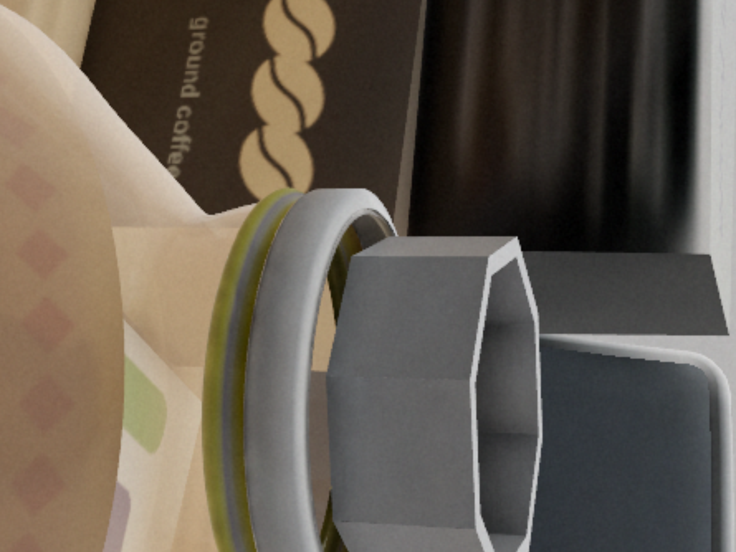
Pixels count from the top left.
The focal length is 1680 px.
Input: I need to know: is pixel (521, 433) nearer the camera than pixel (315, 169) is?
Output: yes
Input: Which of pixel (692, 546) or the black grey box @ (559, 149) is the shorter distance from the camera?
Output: the black grey box @ (559, 149)
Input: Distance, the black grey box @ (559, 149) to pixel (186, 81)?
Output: 10.5 cm
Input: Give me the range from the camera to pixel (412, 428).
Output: 11.1 cm
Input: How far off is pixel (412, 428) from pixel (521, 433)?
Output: 2.3 cm
